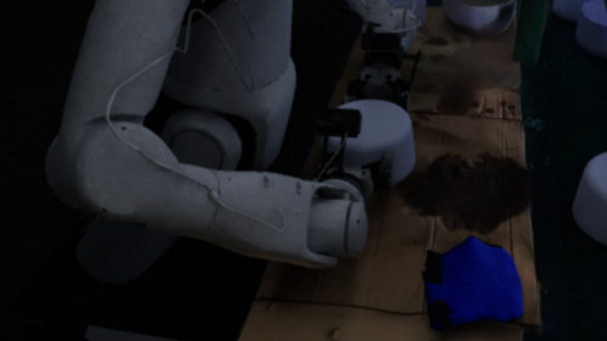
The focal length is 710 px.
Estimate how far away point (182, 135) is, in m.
1.151
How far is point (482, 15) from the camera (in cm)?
157.7
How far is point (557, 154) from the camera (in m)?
1.276
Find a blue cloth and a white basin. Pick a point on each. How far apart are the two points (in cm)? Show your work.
Blue cloth: at (480, 294), depth ≈ 96.3 cm
White basin: at (485, 1), depth ≈ 166.0 cm
Offset in the image plane ≈ 54.8 cm
Depth offset = 166.0 - 96.3 = 69.7 cm
Total distance = √(offset in the image plane² + depth offset²) = √(54.8² + 69.7²) = 88.7 cm
